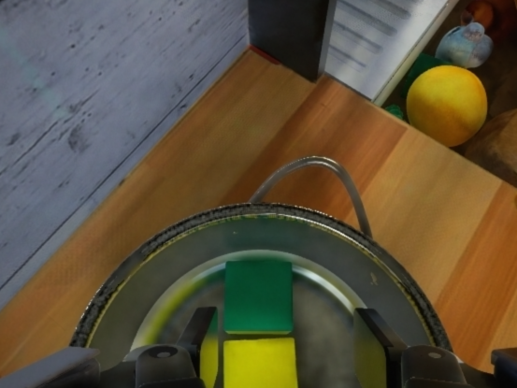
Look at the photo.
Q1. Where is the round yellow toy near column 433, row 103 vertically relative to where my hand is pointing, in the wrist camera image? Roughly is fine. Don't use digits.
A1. Up: four inches

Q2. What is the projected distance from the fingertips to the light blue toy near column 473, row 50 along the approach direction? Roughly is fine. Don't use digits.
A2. Eight inches

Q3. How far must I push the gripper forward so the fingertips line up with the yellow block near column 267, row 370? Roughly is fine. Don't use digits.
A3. One inch

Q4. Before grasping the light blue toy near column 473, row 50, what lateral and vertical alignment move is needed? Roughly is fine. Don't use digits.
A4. Right: seven inches / up: seven inches

